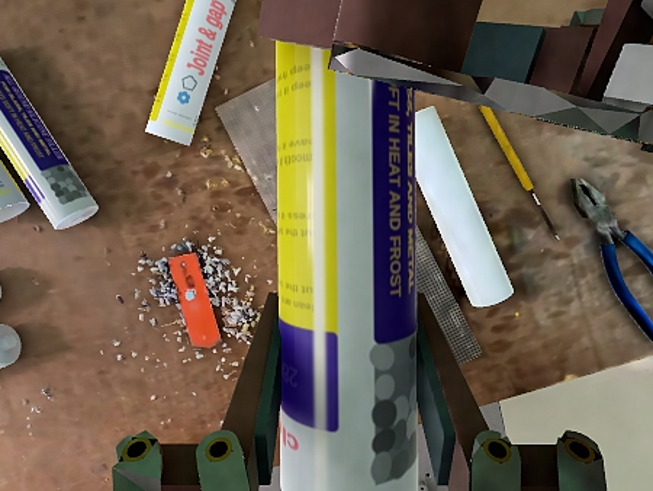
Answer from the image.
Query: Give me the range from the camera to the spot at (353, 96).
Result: About 11.9 cm from the camera.
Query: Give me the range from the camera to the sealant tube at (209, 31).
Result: About 42.4 cm from the camera.
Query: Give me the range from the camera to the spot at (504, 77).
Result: About 12.6 cm from the camera.
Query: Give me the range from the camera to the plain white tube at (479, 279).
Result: About 44.9 cm from the camera.
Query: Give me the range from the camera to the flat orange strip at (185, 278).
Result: About 49.0 cm from the camera.
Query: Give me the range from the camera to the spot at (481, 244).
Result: About 44.3 cm from the camera.
